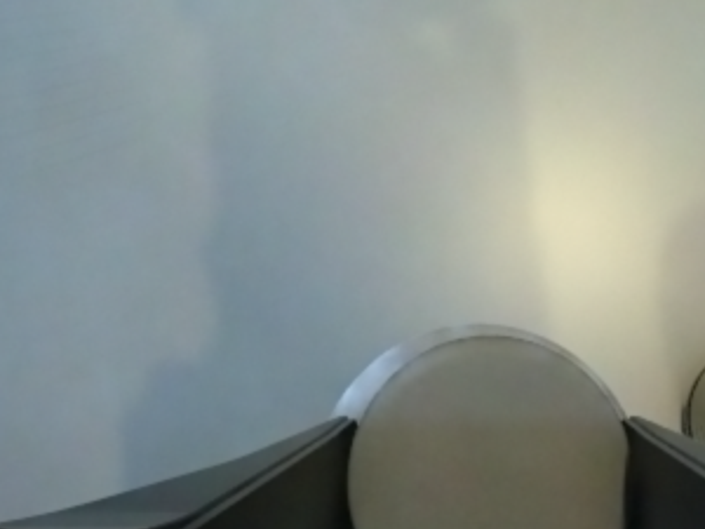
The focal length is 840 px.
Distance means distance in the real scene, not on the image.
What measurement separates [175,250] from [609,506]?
0.735ft

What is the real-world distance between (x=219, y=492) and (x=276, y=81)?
260 mm

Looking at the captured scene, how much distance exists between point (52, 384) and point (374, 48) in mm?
163

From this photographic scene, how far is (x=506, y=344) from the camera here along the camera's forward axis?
0.118 metres

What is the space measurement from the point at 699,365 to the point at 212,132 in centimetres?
19.2

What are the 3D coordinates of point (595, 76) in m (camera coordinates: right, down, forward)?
(0.090, -0.070, 0.301)

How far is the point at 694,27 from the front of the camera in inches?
11.79

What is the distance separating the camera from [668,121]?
29.2 centimetres

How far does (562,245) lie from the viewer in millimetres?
287

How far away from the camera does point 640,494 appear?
105 millimetres

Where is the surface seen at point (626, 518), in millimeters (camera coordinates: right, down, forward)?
(37, 34, 109)

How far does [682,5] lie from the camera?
30.2 cm

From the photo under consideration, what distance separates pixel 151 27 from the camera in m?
0.333

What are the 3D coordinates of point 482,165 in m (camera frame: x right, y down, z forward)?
(0.048, -0.036, 0.299)

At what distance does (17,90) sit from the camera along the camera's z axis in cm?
33.4

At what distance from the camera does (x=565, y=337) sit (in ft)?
0.917
